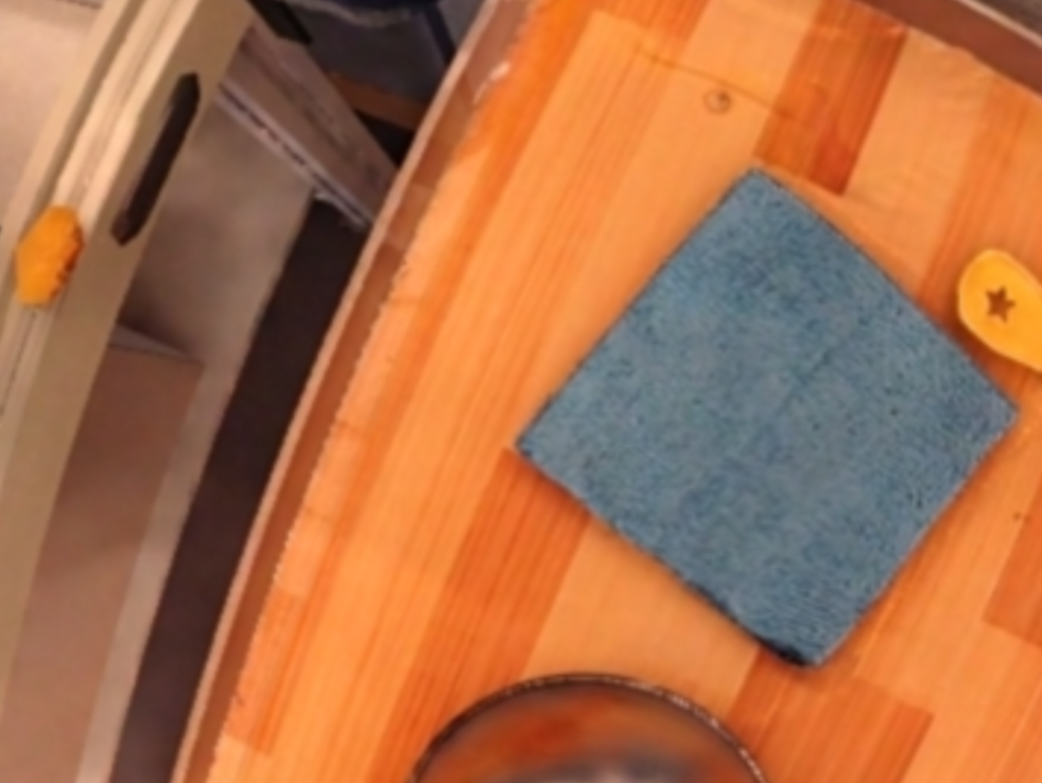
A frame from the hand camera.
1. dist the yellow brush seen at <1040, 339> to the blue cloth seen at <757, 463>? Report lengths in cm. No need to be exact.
10 cm.
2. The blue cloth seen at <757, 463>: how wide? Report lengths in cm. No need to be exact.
11 cm.
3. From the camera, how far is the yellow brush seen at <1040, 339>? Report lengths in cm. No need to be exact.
26 cm.
